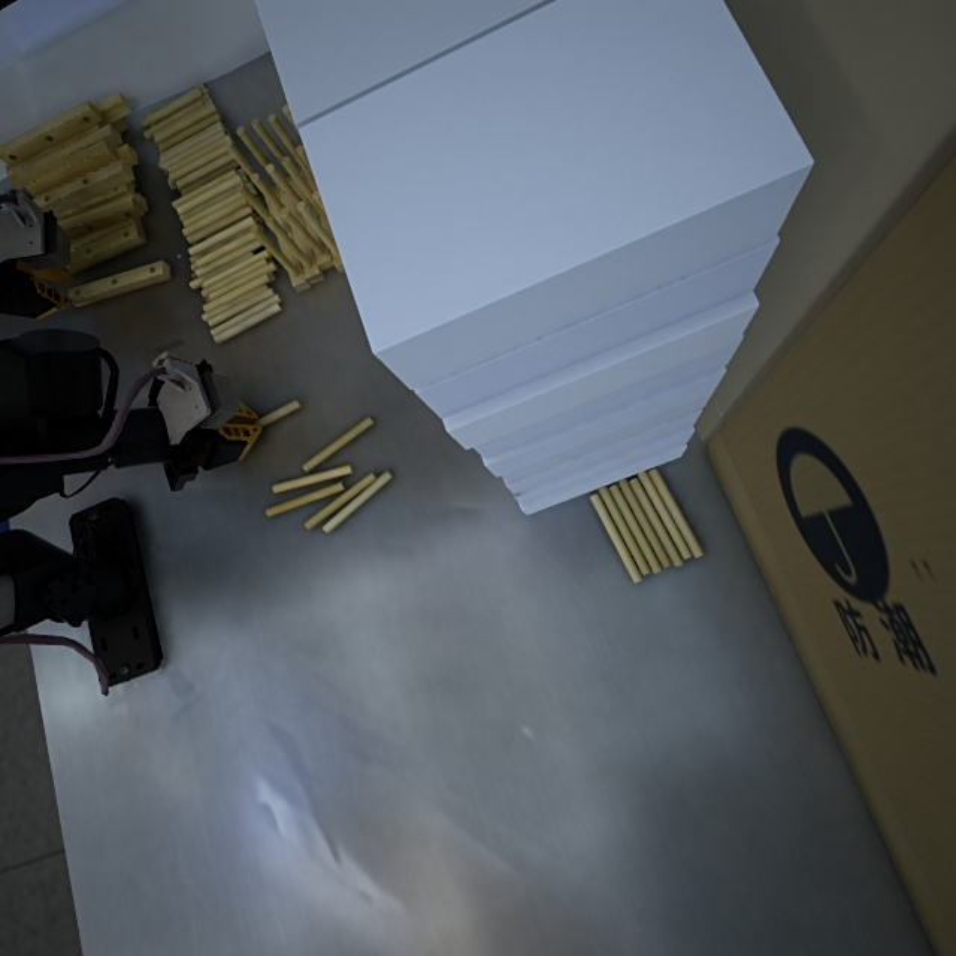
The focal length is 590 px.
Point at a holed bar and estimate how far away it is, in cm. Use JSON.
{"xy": [90, 223], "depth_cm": 72.0}
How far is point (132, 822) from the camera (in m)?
0.622
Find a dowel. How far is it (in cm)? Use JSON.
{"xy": [674, 550], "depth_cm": 55.0}
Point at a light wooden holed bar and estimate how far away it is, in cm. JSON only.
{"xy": [138, 274], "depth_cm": 71.5}
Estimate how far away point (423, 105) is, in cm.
20.8
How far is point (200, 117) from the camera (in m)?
0.724
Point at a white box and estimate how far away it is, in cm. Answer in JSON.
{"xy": [708, 326], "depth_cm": 25.9}
